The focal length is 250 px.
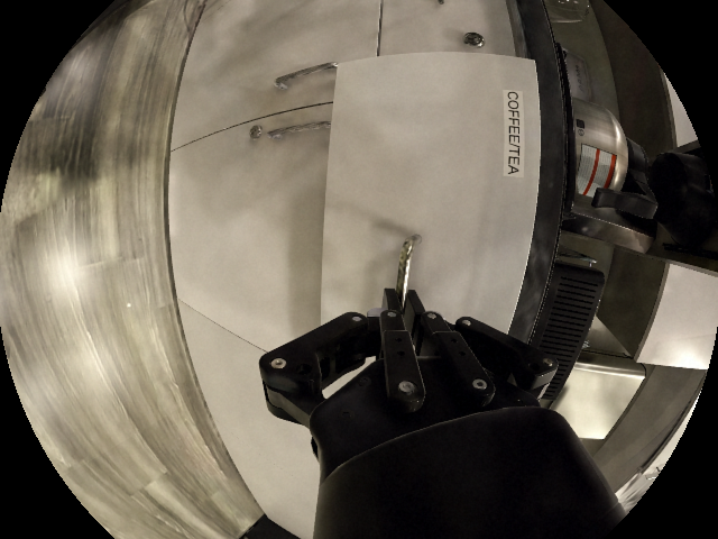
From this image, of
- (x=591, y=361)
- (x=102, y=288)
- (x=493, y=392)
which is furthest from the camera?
(x=591, y=361)

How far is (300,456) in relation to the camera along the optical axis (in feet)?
1.584

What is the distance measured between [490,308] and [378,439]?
13.5 centimetres

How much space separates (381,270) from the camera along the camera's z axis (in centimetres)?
19.0

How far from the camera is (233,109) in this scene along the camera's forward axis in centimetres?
33.4

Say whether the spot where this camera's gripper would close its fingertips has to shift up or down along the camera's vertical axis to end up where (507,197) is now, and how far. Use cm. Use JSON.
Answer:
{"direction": "up", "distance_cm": 7.0}

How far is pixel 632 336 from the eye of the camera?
367 mm

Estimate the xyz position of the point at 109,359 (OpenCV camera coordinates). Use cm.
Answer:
(-68.6, 24.8, 40.9)

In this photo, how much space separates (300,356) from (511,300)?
14.3 cm

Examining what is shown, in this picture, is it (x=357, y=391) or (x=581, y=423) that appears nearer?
(x=357, y=391)

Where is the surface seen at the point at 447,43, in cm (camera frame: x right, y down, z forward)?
(9.8, -25.1, 18.5)

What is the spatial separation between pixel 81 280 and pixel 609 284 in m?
1.534

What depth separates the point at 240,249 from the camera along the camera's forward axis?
38.8cm

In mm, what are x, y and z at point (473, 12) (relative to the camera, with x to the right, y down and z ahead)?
(133, -296, 156)

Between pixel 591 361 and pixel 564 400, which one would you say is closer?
pixel 591 361

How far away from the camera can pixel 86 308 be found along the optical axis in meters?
0.352

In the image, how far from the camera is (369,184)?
0.178 m

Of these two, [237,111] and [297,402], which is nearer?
[297,402]

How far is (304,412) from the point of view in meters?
0.072

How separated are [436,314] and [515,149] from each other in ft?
0.389

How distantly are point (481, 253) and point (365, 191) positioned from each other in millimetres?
95

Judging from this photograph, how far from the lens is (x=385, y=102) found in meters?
0.157

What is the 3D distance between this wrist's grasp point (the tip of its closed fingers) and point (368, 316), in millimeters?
43

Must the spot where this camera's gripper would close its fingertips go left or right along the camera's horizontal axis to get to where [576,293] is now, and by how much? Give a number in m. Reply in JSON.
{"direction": "right", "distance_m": 0.310}

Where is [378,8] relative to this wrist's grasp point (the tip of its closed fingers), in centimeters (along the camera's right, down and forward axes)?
(-0.1, -36.3, 2.6)

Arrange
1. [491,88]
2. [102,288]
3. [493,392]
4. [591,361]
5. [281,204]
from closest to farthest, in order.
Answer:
1. [493,392]
2. [491,88]
3. [281,204]
4. [102,288]
5. [591,361]

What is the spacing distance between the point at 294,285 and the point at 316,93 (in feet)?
0.875
